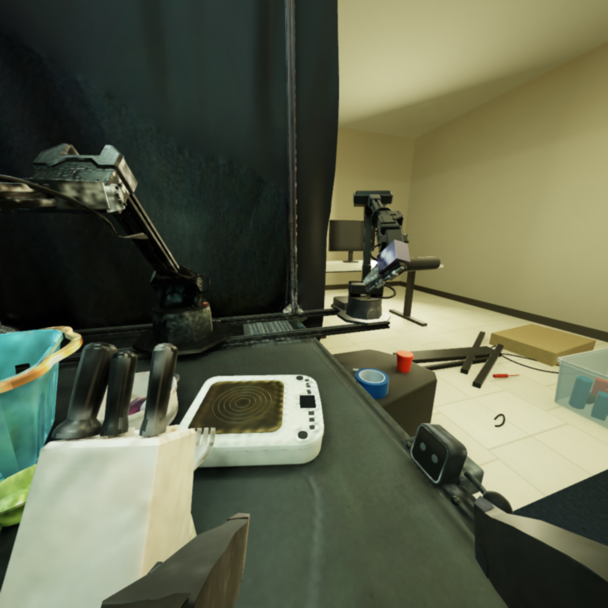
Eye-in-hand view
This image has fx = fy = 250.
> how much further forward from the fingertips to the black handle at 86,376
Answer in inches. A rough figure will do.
approx. 4 inches
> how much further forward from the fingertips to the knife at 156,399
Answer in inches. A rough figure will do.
approx. 4 inches
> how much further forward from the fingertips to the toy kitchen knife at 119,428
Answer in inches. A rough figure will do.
approx. 4 inches
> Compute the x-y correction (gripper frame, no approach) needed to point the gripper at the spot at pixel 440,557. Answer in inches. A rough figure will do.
right: 4 inches / down: 6 inches
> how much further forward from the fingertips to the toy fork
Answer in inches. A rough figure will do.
approx. 6 inches
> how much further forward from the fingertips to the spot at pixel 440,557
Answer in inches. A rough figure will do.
approx. 6 inches
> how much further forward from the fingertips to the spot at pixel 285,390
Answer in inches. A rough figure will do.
approx. 12 inches
